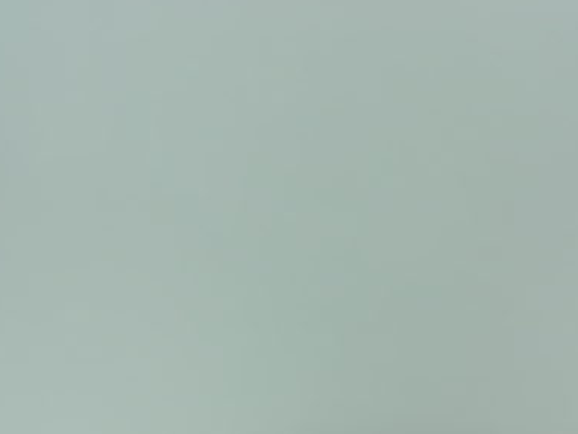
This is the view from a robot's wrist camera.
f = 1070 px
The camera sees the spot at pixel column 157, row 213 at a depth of 282 millimetres.
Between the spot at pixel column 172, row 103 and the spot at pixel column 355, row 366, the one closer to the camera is the spot at pixel column 355, row 366.
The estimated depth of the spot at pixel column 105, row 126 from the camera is 300 millimetres.
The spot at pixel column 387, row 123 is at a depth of 296 millimetres.
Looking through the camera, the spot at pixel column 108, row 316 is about 264 millimetres away.
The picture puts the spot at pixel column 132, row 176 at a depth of 289 millimetres.
